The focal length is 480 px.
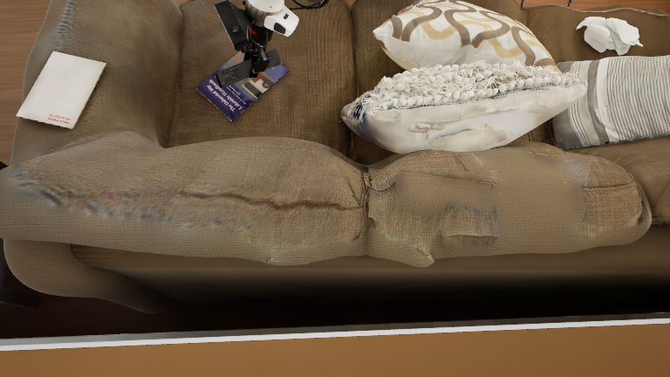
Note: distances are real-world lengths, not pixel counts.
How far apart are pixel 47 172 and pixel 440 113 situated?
0.78 m

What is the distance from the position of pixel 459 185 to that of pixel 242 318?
3.349 ft

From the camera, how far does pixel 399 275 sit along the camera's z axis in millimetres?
1081

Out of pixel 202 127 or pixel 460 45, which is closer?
pixel 460 45

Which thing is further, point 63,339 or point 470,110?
point 63,339

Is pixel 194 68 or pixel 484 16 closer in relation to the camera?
pixel 484 16

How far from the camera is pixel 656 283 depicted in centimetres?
117.0

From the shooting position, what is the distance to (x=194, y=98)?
141.5cm

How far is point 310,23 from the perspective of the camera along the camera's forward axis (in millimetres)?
1503

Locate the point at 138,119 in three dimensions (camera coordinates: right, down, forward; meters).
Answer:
(-0.481, -0.167, 1.183)

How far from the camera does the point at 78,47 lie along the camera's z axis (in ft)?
3.85

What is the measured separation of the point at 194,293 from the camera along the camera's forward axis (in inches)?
53.19

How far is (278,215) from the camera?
0.91 metres

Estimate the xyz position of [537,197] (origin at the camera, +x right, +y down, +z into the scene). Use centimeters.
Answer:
(39.3, 1.8, 93.8)

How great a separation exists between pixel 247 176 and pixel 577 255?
2.260ft

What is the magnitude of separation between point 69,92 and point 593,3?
2168 millimetres

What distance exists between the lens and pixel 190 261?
98.4 centimetres

